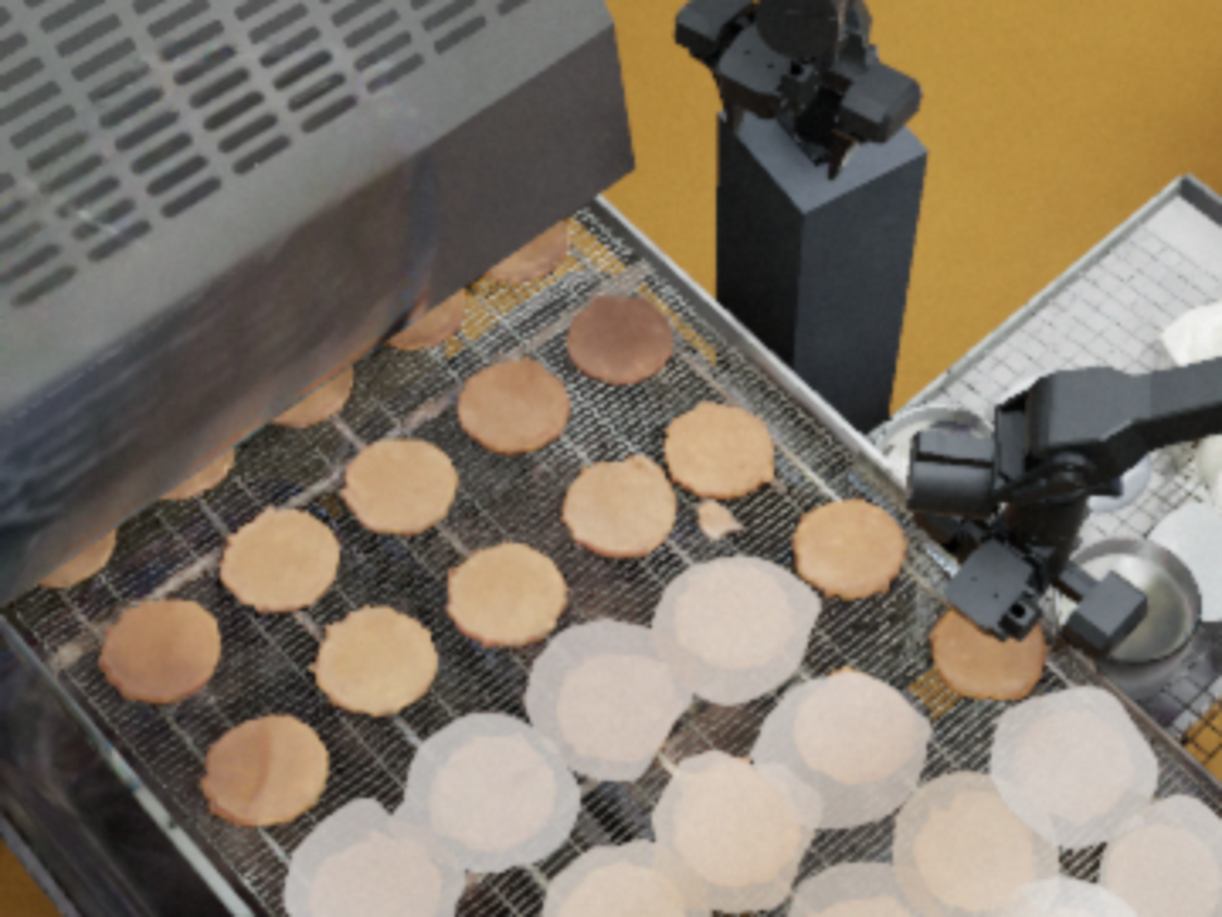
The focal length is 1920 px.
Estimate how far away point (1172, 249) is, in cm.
212.8
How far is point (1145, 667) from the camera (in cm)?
176.9
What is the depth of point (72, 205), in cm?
132.5
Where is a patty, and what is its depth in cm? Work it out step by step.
Position in the image: (497, 582)
Edge pixels: (458, 630), (552, 567)
Size in pixels = √((552 - 458)² + (630 - 567)²) = 113 px
True size ≈ 9.0 cm
Distance = focal length · true size / size in pixels = 1920 · 9.0 / 113 = 152.9 cm
